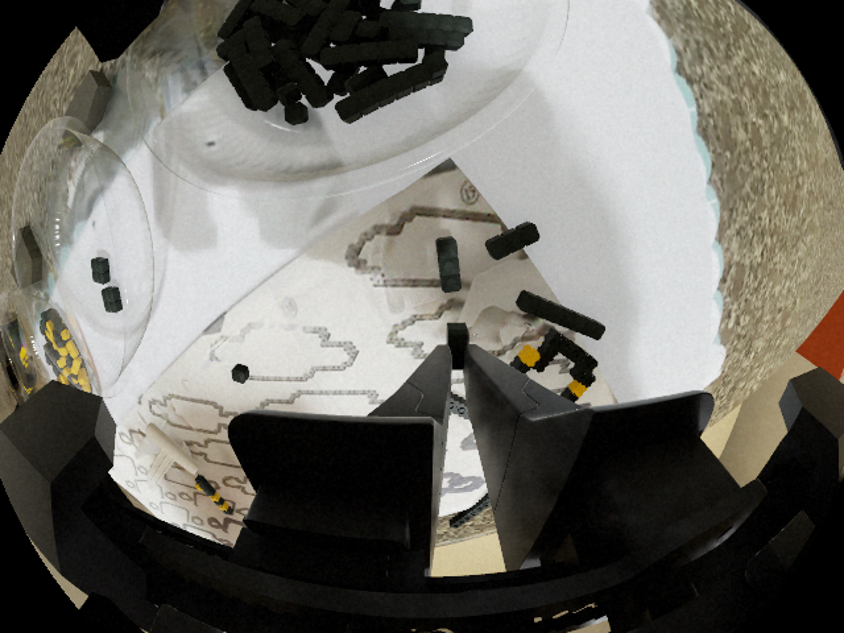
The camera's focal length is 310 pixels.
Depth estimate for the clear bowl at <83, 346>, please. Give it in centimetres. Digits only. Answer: 12.7
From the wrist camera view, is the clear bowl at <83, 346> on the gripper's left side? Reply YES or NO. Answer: YES
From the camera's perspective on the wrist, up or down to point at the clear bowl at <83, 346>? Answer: down
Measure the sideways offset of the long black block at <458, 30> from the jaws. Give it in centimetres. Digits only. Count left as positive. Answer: -0.3
